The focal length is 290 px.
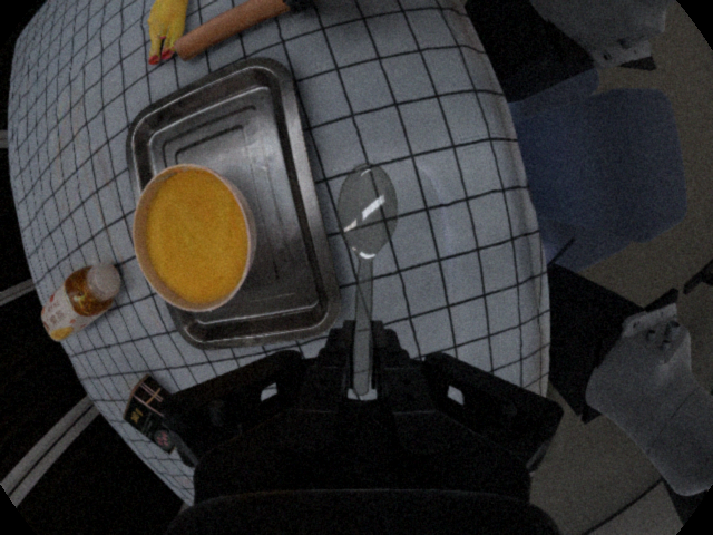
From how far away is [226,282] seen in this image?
21.4 cm

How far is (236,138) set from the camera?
0.223 m

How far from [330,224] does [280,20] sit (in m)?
0.207

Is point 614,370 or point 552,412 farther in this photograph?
point 614,370

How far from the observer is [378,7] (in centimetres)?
18.8

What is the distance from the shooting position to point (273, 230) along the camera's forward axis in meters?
0.245

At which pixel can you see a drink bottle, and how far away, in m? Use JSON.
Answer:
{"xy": [71, 308], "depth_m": 0.211}

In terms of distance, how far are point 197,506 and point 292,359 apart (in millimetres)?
80

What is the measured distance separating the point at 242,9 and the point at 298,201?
194 mm

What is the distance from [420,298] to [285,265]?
127 mm

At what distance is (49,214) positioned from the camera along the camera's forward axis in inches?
9.42

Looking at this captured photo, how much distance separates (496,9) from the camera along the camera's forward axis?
22.4 centimetres

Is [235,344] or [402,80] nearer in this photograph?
[402,80]

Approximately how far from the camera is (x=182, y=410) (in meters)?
0.066

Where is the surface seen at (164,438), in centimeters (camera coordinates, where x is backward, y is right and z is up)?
(-27.5, -25.6, -22.8)

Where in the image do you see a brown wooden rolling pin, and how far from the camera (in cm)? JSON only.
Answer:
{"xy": [252, 8], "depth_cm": 17.0}

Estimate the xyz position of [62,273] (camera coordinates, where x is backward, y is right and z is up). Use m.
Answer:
(-0.264, -0.431, -0.009)

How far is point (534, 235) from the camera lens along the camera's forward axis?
24.2 centimetres

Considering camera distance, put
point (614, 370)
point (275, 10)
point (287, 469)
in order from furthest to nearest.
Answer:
1. point (614, 370)
2. point (275, 10)
3. point (287, 469)
